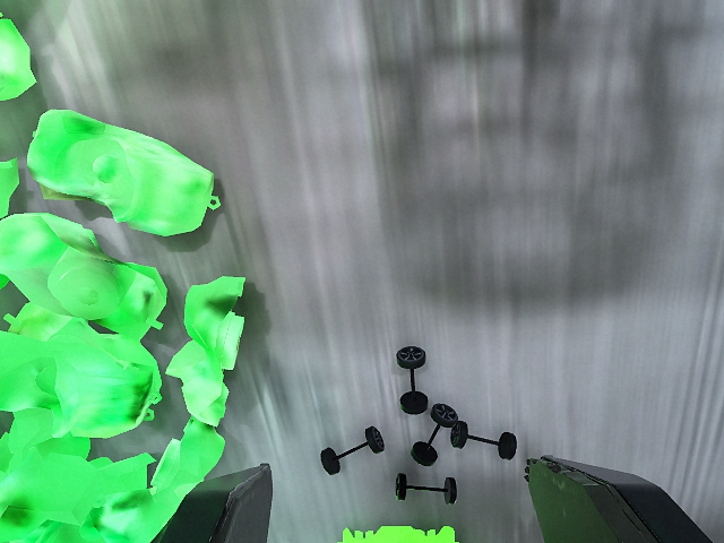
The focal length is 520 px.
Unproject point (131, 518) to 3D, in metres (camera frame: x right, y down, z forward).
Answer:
(-0.090, 0.096, 0.202)

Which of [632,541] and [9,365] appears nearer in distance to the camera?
[632,541]

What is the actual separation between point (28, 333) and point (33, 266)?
3.3cm

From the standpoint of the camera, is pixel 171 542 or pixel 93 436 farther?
pixel 93 436

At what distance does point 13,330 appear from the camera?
0.196 metres

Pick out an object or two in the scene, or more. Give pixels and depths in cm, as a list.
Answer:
- black dumbbell-shaped rod (417, 403): 22.4 cm

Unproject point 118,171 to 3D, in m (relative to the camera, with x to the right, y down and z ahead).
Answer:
(-0.083, -0.034, 0.176)

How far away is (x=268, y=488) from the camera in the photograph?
9.9cm

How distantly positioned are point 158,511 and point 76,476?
0.137 ft

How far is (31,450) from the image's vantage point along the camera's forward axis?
19.5 cm

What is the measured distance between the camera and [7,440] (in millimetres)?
231

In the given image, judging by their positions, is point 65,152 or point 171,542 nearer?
point 171,542

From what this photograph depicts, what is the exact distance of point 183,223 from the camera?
0.184 metres

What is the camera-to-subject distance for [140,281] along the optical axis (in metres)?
0.204

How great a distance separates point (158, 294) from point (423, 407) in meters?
0.118

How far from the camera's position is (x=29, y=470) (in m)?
0.189

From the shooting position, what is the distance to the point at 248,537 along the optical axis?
0.080 metres

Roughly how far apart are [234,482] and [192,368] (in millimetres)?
117
